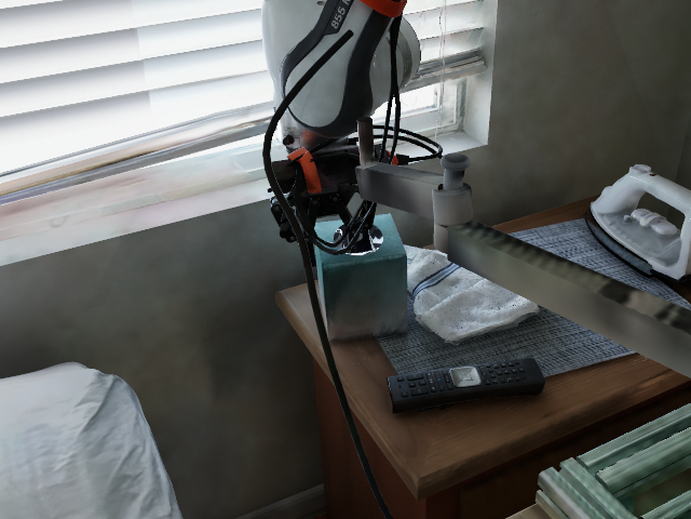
The distance from the camera to point (553, 492) is 616mm.
The distance from the camera to the white iron @ (665, 251) is 1068mm.
The distance from the camera to the black remote @ (428, 395) is 872mm.
The distance from the camera to point (500, 128) is 1264mm.
The distance from the camera to point (608, 84) is 1325mm.
The distance from the camera to point (541, 22) is 1195mm.
Point (532, 218) appears at a camera distance of 1268mm.
